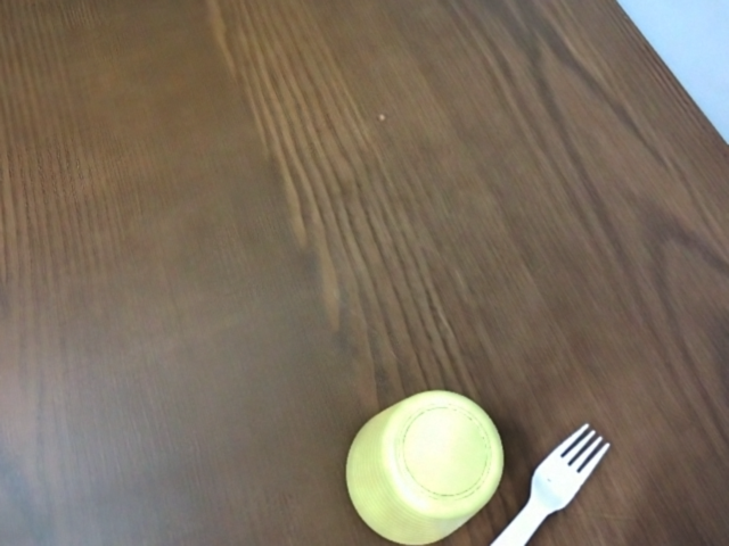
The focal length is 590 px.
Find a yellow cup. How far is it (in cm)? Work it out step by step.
Position in the image: (411, 449)
Edges: (386, 409), (463, 524)
Span in the image = sqrt((463 - 386)^2 + (524 - 409)^2) = 138 px
Real span: about 6.1 cm
Distance = focal length * real span / span in the image = 590 * 6.1 / 138 = 26.1 cm
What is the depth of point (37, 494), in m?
0.31
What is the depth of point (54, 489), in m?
0.32
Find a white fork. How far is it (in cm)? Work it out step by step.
Position in the image: (550, 494)
Edges: (532, 479), (565, 504)
Span in the image = sqrt((565 - 532)^2 + (504 - 479)^2) = 41 px
Real span: about 2.3 cm
Distance = focal length * real span / span in the image = 590 * 2.3 / 41 = 33.1 cm
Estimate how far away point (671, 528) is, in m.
0.34
